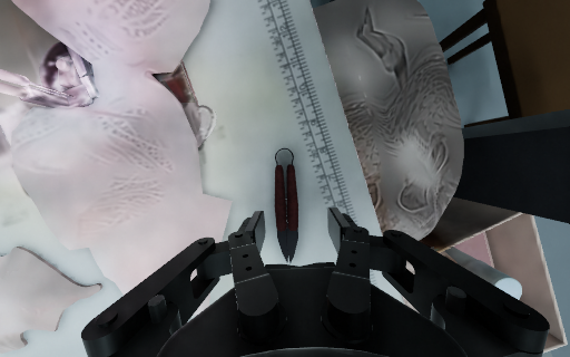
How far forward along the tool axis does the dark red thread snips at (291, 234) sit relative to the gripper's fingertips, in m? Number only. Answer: 0.017
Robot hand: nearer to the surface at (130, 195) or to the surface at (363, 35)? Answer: surface at (130, 195)
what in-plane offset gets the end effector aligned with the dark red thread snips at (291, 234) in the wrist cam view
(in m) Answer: left by 0.004, then down by 0.019
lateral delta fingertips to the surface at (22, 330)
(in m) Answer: left by 0.267
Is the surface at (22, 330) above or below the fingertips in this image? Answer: below
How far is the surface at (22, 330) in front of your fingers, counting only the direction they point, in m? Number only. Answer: 0.007
